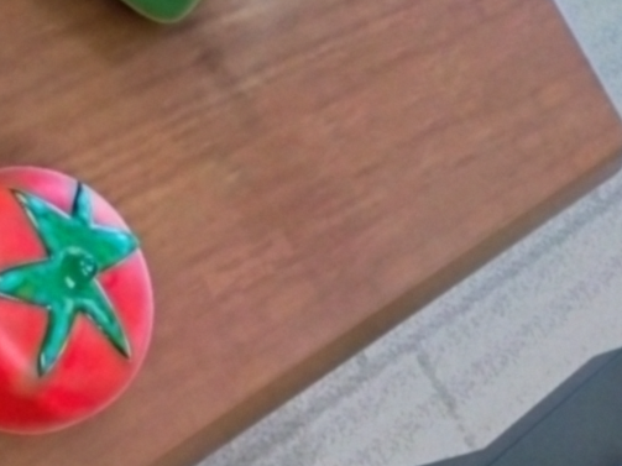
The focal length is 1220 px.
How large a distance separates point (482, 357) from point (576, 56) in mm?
1028

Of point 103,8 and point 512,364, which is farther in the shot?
point 512,364

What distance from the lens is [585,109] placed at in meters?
0.453

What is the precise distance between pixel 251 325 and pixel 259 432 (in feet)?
3.034

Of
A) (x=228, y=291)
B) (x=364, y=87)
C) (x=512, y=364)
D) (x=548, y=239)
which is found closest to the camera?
(x=228, y=291)

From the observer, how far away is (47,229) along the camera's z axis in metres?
0.255

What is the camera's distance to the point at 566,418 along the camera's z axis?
492 mm

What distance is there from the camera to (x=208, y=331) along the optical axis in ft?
1.069

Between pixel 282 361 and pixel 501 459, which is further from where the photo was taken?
pixel 501 459

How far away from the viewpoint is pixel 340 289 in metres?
0.358

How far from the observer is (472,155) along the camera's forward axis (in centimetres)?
41.0

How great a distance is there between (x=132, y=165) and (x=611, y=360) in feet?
0.879

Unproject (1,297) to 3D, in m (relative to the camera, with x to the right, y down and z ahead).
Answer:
(-0.063, 0.013, 0.243)

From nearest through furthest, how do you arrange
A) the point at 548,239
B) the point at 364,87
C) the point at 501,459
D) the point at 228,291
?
1. the point at 228,291
2. the point at 364,87
3. the point at 501,459
4. the point at 548,239

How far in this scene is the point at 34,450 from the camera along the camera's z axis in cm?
28.5

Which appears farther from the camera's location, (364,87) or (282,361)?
(364,87)

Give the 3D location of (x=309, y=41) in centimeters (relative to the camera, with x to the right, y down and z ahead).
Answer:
(-0.1, -6.0, 38.4)

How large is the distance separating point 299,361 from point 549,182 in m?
0.133

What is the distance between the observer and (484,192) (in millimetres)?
407

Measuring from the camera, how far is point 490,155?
1.362 ft

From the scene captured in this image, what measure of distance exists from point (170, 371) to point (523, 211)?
6.05 inches

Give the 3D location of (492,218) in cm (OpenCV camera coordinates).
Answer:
(5.9, -0.5, 40.6)

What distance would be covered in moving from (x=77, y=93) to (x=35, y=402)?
107 mm
